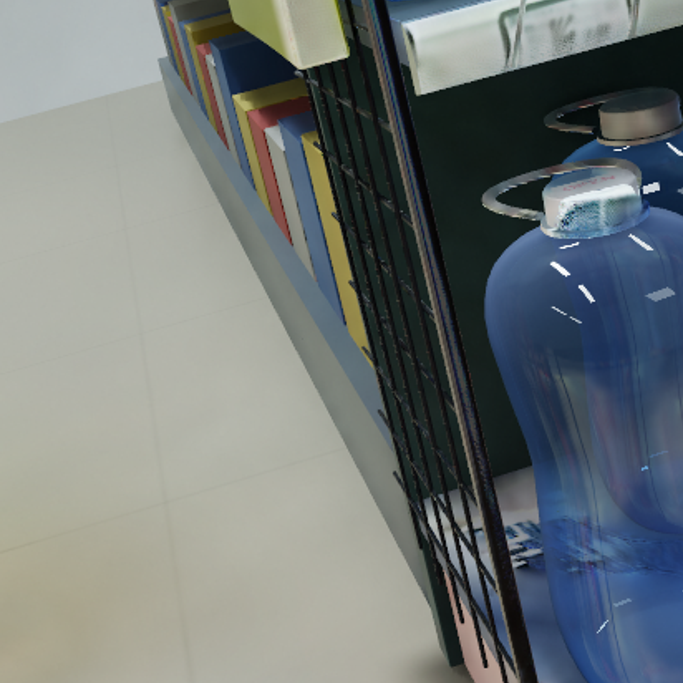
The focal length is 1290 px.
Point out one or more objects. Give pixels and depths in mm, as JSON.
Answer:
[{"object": "water jug", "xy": [655, 556], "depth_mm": 660}]

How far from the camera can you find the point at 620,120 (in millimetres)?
778

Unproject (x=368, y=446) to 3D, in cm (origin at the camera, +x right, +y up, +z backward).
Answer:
(2.5, -9.8, -120.7)

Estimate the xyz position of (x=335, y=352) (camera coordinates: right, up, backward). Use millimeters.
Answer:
(-6, -10, -1276)

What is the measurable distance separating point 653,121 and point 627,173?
129mm

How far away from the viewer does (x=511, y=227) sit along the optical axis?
3.003ft

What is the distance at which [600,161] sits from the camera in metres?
0.73

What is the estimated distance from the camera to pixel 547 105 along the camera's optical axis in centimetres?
89.1

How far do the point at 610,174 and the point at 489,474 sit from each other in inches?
6.65

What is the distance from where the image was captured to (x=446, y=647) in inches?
40.15

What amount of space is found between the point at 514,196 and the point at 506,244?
3.5cm

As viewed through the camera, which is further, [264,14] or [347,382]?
[347,382]

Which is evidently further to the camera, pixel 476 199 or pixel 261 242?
pixel 261 242

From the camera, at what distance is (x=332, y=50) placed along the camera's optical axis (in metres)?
0.59

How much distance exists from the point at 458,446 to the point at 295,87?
3.131 ft

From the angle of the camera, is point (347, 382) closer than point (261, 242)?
Yes

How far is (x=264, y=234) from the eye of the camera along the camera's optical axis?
67.19 inches

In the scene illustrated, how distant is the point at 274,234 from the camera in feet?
5.57
